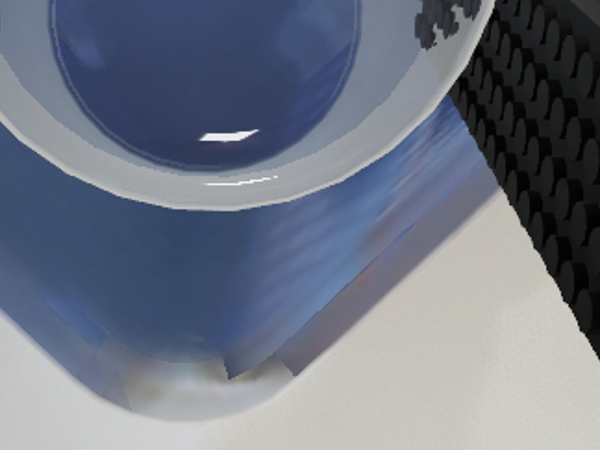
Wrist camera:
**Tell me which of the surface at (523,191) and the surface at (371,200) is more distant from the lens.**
the surface at (371,200)

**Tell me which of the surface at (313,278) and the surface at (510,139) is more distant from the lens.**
the surface at (313,278)

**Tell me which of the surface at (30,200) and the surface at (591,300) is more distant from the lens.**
the surface at (30,200)

